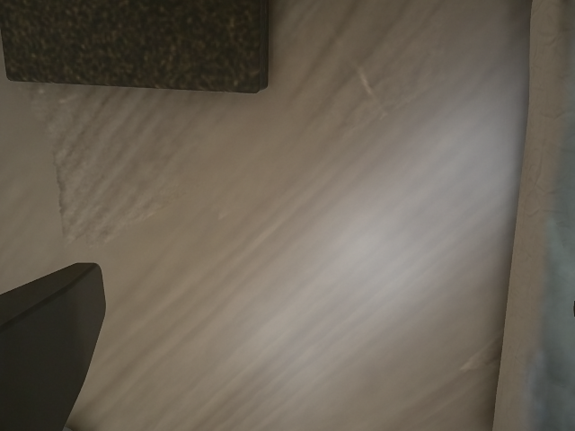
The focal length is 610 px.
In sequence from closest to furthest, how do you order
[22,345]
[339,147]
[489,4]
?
1. [22,345]
2. [489,4]
3. [339,147]

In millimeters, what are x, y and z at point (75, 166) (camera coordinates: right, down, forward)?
(-76, -18, 218)

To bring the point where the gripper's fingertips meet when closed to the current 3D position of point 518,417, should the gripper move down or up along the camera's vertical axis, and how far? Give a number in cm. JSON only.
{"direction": "down", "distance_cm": 4.1}

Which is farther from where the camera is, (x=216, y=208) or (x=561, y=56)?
(x=216, y=208)

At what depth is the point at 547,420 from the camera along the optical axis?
15.7 centimetres

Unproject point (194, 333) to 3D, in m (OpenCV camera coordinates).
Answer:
(-0.035, 0.044, 0.229)

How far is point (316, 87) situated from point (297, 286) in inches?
2.72

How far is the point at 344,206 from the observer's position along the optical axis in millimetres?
200

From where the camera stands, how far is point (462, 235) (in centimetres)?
19.4

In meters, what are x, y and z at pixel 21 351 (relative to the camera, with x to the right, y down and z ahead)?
(-0.036, 0.019, 0.083)

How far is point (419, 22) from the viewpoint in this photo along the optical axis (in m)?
0.18

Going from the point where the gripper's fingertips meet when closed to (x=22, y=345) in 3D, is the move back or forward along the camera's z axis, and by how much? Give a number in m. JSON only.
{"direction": "back", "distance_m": 0.029}

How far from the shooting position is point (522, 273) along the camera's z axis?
16.3 cm

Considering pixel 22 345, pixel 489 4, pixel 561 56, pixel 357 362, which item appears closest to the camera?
pixel 22 345

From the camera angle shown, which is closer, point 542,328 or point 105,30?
point 542,328

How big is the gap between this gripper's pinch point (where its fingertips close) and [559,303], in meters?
0.07

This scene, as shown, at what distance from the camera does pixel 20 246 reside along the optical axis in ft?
0.77

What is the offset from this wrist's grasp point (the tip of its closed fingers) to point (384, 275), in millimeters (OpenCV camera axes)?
(23, 6, 92)

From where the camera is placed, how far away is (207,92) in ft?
0.65

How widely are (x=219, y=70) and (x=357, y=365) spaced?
0.11 meters

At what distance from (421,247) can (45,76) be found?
13.3cm

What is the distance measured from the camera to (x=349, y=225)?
201 millimetres

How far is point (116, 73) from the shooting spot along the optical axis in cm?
18.8

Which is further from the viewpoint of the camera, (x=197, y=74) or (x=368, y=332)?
(x=368, y=332)

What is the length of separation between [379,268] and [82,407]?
0.464ft

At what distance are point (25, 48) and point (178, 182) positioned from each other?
6.4 centimetres

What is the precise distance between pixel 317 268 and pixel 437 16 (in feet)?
0.29
